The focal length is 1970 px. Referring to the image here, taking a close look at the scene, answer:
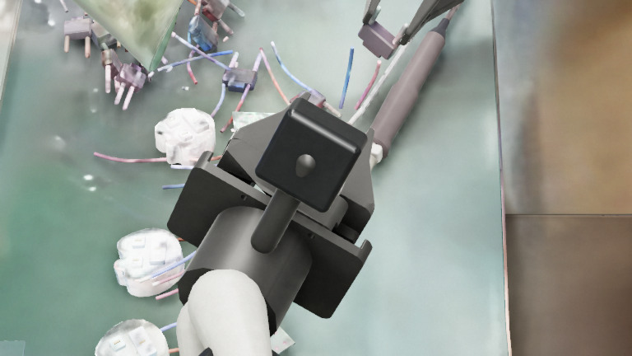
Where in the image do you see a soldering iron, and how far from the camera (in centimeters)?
(406,86), 130.5 centimeters

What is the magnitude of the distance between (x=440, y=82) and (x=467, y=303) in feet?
0.62

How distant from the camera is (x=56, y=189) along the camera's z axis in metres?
1.28

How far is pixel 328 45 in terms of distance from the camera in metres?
1.36

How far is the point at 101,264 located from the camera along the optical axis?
1.24 metres

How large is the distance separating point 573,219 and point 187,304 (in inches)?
27.07

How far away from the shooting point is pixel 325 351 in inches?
46.75

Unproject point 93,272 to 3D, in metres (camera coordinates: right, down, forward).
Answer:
(-0.139, 0.059, 1.233)

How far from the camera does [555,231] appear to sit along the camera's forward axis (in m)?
1.65

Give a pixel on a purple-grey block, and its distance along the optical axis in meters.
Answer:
(380, 39), 1.133 meters

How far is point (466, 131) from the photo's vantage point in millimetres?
1303

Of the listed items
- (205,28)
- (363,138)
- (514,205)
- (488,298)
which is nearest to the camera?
(363,138)

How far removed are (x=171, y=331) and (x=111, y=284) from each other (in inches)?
2.14

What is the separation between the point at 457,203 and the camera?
1.26 meters

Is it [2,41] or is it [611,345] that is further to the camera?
[611,345]

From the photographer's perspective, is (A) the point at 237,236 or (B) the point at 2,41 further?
(B) the point at 2,41

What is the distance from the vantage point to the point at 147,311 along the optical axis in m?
1.21

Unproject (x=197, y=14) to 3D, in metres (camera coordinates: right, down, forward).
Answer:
(-0.082, -0.112, 1.352)

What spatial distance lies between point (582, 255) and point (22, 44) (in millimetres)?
551
